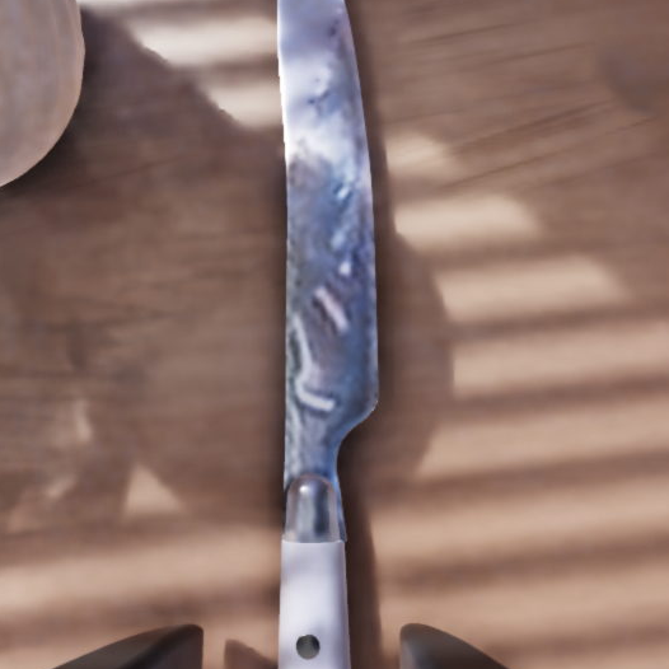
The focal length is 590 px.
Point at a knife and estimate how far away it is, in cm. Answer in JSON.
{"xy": [310, 639], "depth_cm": 11.9}
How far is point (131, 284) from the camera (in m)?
0.139
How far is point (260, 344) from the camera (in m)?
0.137
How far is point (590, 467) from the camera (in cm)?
13.4
